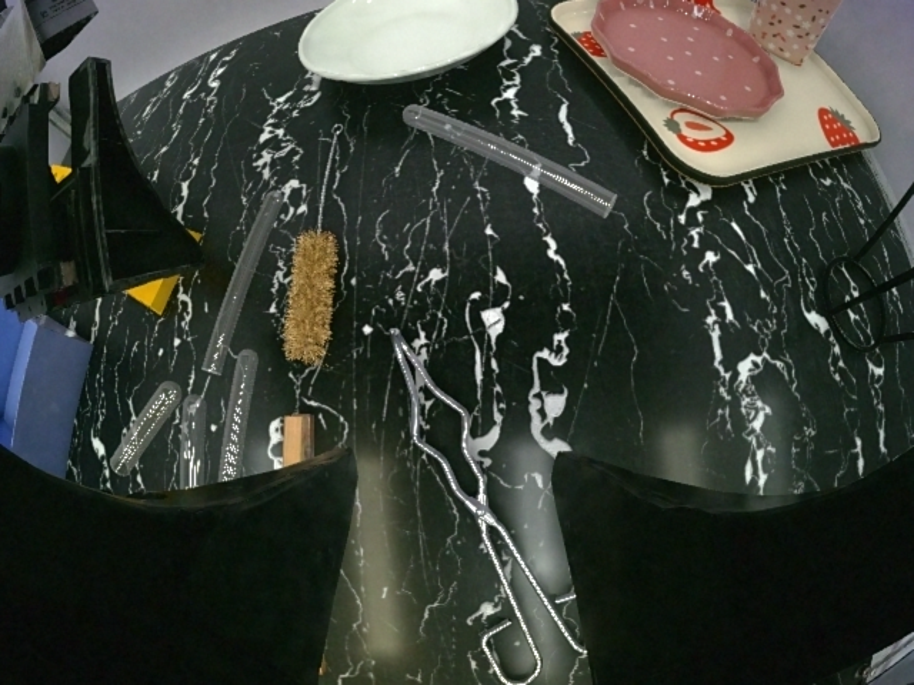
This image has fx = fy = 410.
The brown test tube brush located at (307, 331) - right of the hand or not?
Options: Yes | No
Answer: No
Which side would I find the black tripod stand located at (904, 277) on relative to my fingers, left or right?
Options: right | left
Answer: right
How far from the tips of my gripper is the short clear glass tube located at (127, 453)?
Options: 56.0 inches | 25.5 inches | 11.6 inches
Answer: 11.6 inches
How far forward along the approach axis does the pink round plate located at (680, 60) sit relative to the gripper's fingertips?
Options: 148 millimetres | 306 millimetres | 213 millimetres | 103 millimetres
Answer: 306 millimetres
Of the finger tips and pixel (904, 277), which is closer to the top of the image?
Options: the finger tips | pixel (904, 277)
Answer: pixel (904, 277)
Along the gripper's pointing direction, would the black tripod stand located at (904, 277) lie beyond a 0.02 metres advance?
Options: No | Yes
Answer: Yes
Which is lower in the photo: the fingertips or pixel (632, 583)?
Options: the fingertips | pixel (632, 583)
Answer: pixel (632, 583)
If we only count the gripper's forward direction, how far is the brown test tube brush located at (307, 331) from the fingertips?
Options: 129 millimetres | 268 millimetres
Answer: 129 millimetres
